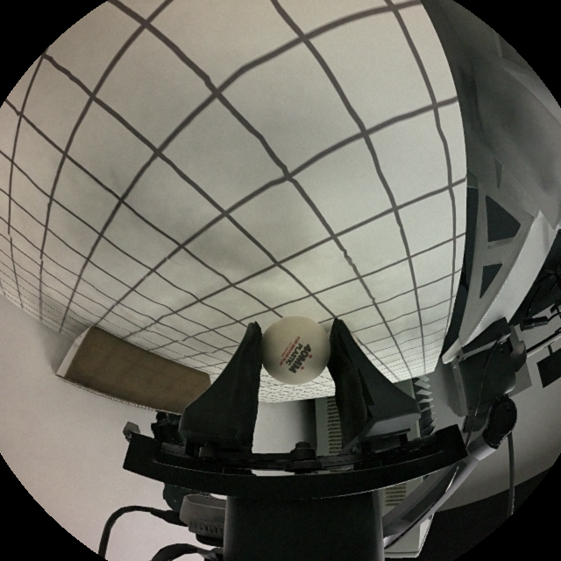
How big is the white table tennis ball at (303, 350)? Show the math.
True span ≈ 3.7 cm
Edge pixels: (260, 350), (330, 350)
Span in the image = 330 − 260 = 70 px
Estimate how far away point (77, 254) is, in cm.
13.0
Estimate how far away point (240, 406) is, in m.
0.07
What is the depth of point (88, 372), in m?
0.19
